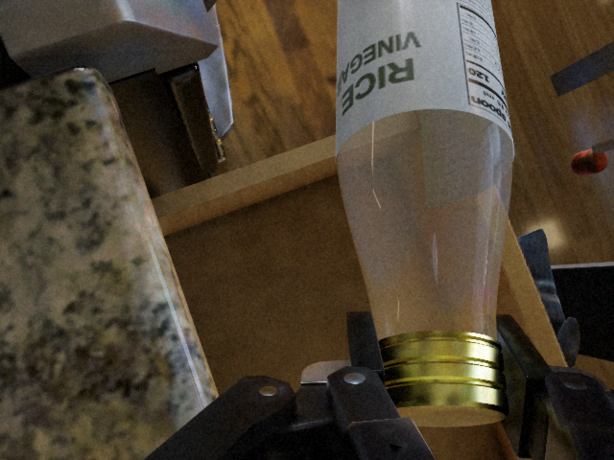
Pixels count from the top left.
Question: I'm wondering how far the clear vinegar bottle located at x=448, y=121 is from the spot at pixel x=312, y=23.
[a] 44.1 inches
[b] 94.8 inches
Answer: a

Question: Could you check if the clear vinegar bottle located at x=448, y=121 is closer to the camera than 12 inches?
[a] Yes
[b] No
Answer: a

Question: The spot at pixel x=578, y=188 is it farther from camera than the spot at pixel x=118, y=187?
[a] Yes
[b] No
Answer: a

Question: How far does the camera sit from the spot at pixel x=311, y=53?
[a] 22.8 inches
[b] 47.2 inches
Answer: b

